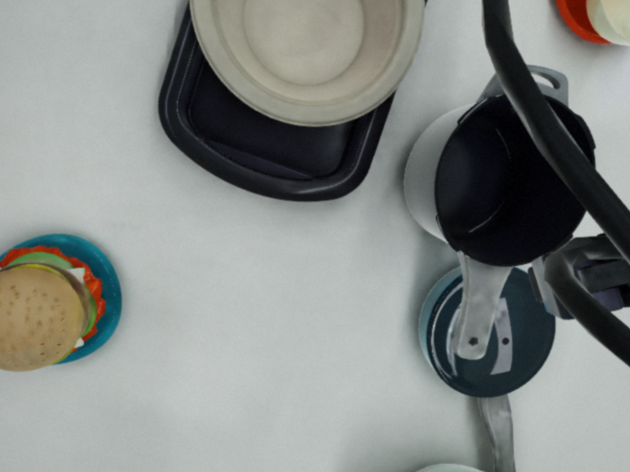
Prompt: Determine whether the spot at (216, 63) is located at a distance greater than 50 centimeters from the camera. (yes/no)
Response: no

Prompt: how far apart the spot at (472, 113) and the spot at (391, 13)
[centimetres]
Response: about 10.3 centimeters

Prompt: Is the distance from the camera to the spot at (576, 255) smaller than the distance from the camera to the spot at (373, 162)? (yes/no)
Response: yes

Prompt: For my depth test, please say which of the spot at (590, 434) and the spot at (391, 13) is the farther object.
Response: the spot at (590, 434)

